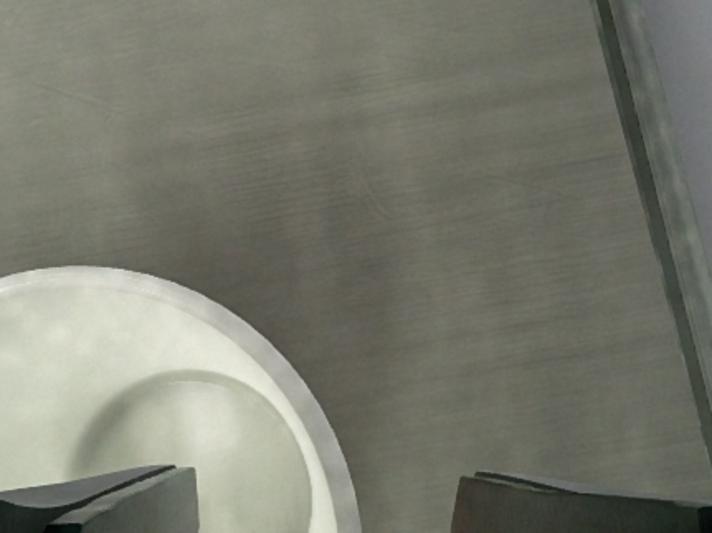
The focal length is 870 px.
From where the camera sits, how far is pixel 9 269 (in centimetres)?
23.9

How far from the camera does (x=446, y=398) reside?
23.5 centimetres

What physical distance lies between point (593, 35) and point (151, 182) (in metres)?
0.13

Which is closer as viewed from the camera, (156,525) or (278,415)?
(156,525)

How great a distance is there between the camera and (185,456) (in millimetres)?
225

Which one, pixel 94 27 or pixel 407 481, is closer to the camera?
pixel 407 481

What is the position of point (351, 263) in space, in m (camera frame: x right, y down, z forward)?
(-0.002, -0.001, 0.240)

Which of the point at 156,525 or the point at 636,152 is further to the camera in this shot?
the point at 636,152

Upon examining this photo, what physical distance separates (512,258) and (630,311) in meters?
0.03

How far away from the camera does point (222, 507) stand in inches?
8.80

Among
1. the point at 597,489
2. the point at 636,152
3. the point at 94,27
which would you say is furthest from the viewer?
the point at 636,152

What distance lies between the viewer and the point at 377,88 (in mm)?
249

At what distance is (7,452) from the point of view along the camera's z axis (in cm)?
17.9

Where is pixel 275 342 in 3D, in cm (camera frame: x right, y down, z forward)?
(-2.2, 2.1, 23.6)

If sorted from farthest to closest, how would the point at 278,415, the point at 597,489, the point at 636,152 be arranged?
the point at 636,152
the point at 278,415
the point at 597,489

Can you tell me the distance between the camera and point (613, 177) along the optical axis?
0.805 feet

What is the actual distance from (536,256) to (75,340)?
131 mm

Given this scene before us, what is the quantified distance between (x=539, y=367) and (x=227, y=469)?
0.284 feet

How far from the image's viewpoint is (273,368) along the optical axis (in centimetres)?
12.4

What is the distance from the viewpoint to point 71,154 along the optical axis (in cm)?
24.4

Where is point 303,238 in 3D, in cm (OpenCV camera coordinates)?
(-1.5, -0.8, 24.1)

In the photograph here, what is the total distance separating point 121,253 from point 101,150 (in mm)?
31

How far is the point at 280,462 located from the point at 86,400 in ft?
0.17
